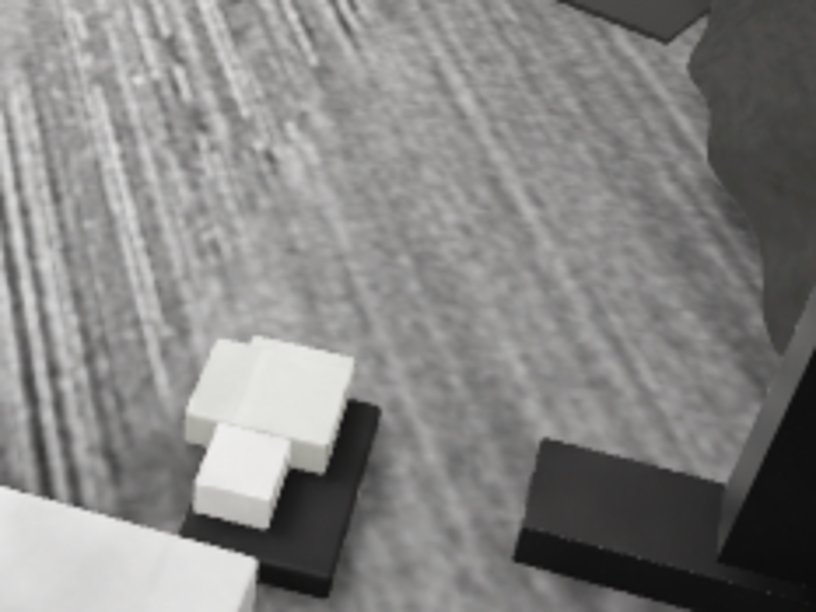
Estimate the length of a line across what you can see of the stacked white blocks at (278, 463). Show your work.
True size ≈ 9.7 cm
Opposite edges: (189, 441), (360, 484)
Size in the image = √((360 - 189)² + (484 - 441)²) = 176 px
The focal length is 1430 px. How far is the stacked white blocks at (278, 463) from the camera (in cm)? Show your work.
Distance = focal length × true size / size in the image = 1430 × 9.7 / 176 = 78.8 cm
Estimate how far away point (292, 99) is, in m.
1.088
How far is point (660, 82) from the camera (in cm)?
113.4
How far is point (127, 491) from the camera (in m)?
0.797
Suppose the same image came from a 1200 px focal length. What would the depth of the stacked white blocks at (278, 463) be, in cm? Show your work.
Distance = focal length × true size / size in the image = 1200 × 9.7 / 176 = 66.1 cm
